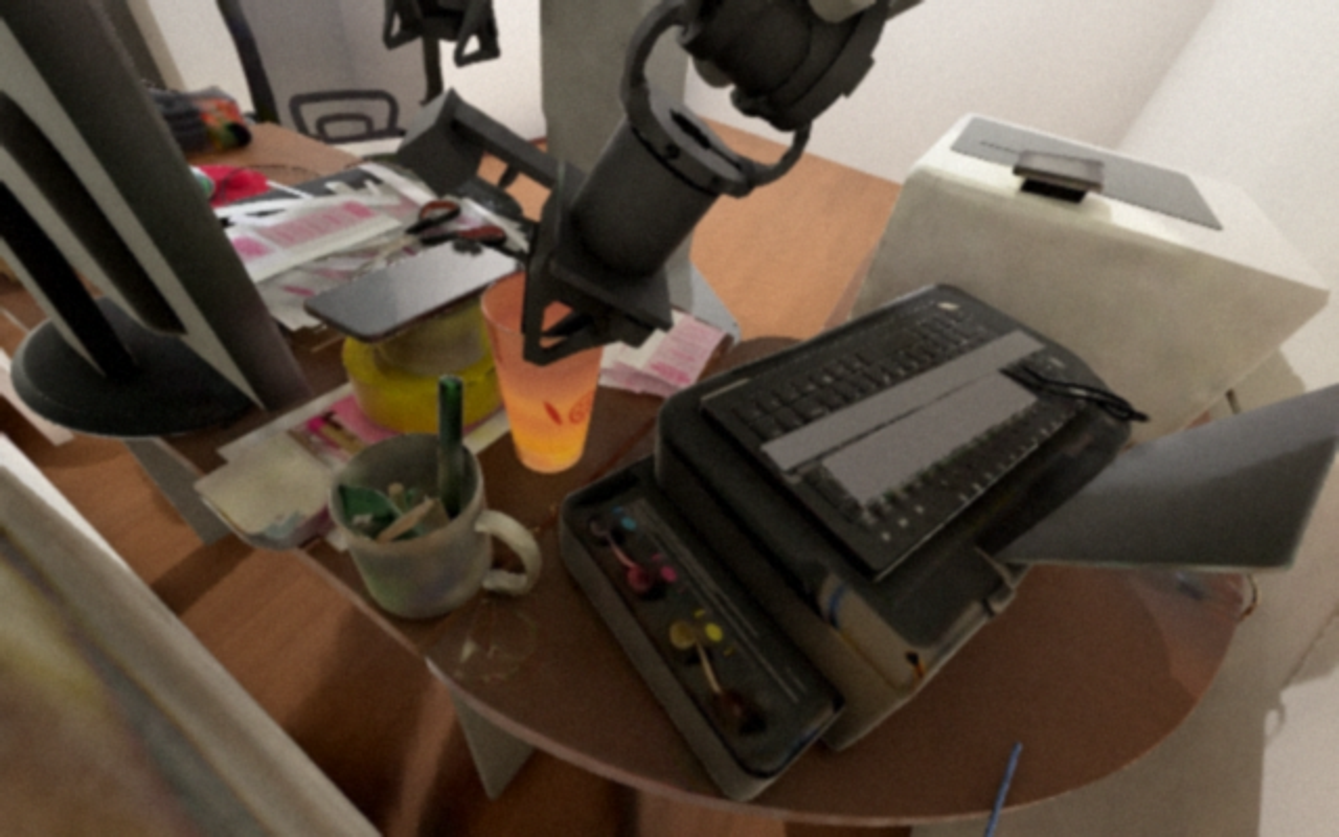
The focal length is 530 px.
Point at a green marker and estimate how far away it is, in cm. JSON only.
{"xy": [446, 402], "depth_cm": 31.1}
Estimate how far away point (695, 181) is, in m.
0.23
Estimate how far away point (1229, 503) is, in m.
0.26
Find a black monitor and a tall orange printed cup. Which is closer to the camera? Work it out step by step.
Black monitor: at (67, 147), depth: about 25.4 cm
Tall orange printed cup: at (538, 394), depth: about 36.5 cm
Comparison: 25.4 < 36.5
Closer to the camera: black monitor
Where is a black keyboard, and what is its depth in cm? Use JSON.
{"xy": [812, 392], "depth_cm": 36.6}
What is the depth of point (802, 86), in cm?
20.8
